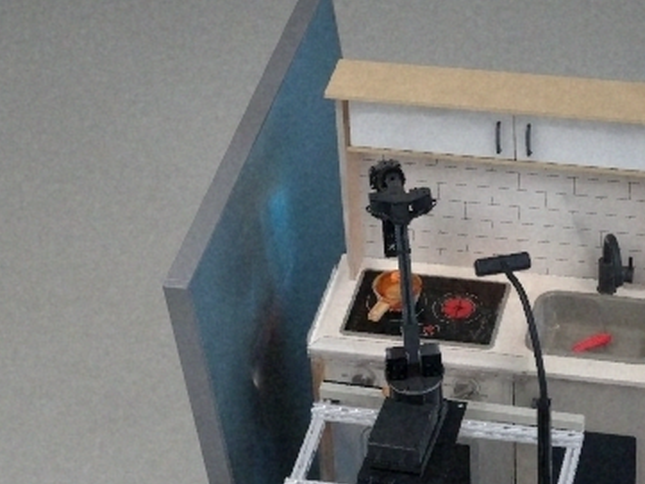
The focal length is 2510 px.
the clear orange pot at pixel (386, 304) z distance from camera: 449 centimeters
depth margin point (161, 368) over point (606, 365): 108 centimeters
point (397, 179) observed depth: 423 centimeters
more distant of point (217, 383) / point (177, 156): Point (177, 156)
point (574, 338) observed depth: 454 centimeters
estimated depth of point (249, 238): 459 centimeters
